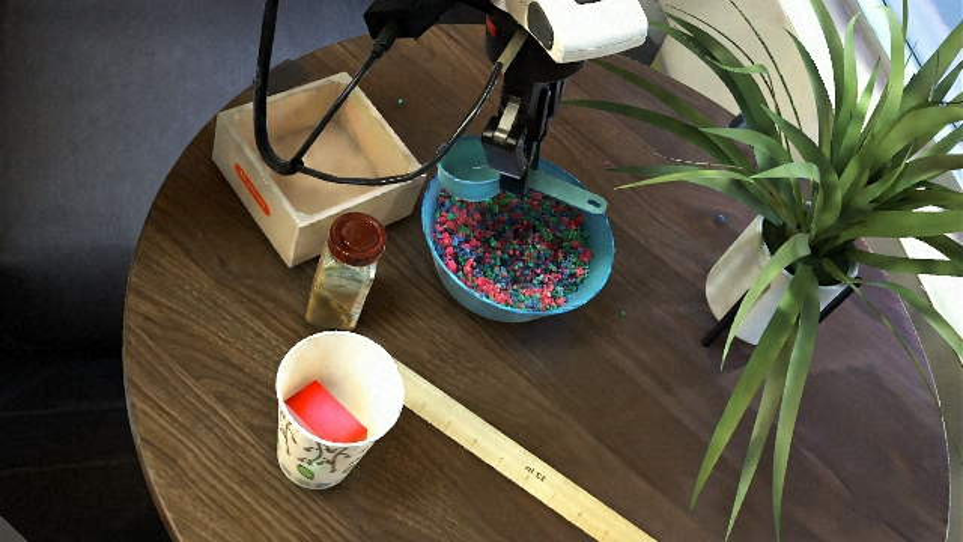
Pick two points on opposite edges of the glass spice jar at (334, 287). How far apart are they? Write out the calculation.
Physical span ≈ 4.5 cm
Endpoints: (313, 280), (365, 298)
Span in the image = √((365 − 313)² + (298 − 280)²) = 55 px
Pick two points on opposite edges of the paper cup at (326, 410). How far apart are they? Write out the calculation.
Physical span ≈ 8.3 cm
Endpoints: (278, 410), (401, 410)
Span in the image = 401 − 278 = 123 px
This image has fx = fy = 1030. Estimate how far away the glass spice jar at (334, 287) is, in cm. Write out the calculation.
Depth = focal length × physical span ÷ span in the image = 1030 × 4.5 ÷ 55 = 84.3 cm
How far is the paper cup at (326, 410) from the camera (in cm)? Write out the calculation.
Depth = focal length × physical span ÷ span in the image = 1030 × 8.3 ÷ 123 = 69.5 cm
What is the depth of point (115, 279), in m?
1.681
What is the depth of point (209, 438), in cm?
77.8
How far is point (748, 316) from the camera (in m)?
0.922
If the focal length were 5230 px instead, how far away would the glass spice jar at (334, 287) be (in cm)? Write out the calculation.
Depth = focal length × physical span ÷ span in the image = 5230 × 4.5 ÷ 55 = 427.9 cm
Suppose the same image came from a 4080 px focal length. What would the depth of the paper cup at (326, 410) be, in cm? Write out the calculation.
Depth = focal length × physical span ÷ span in the image = 4080 × 8.3 ÷ 123 = 275.3 cm
